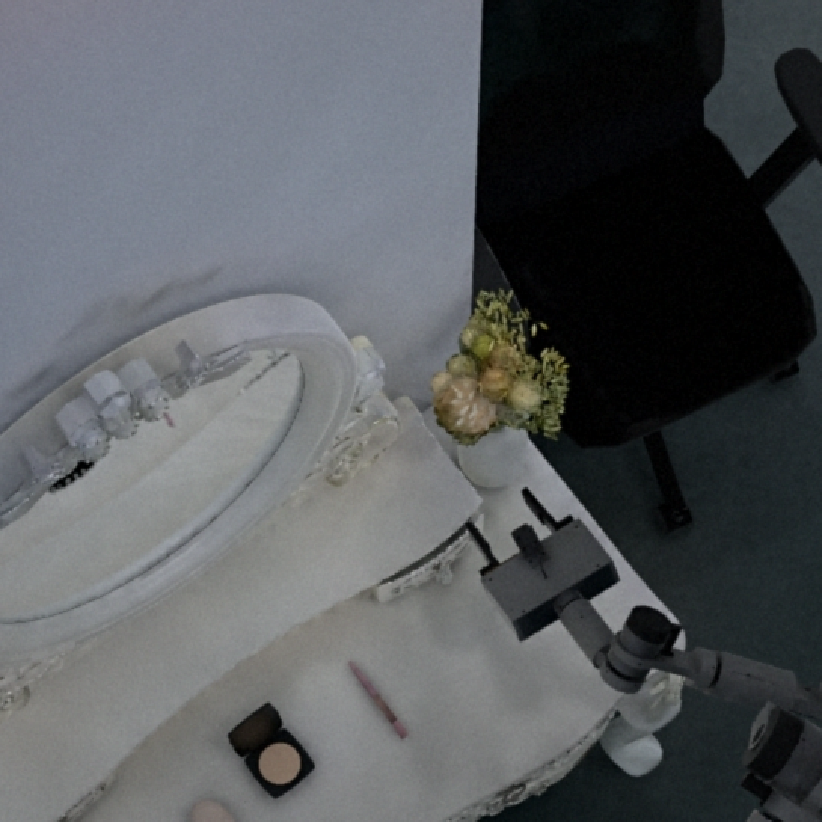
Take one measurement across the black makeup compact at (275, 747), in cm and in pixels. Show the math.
Actual size ≈ 6.7 cm
Edges: (249, 768), (292, 735)
Size in pixels = √((292 − 249)² + (768 − 735)²) = 54 px
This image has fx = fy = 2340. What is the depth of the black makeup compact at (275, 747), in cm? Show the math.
Depth = focal length × actual size ÷ size in pixels = 2340 × 6.7 ÷ 54 = 290.3 cm
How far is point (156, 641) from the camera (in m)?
2.87
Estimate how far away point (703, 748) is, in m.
3.68
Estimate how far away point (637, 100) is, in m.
3.40
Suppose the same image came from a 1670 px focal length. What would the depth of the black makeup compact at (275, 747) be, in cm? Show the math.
Depth = focal length × actual size ÷ size in pixels = 1670 × 6.7 ÷ 54 = 207.2 cm
